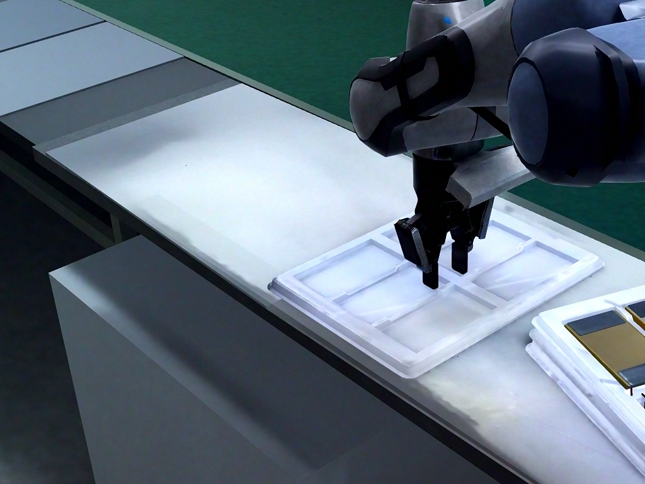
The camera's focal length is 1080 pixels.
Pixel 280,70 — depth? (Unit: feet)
approx. 6.5 feet
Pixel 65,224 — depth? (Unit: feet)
approx. 10.1 feet
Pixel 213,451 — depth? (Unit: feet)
approx. 4.7 feet
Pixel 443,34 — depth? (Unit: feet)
approx. 3.0 feet
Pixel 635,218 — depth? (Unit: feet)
approx. 4.7 feet
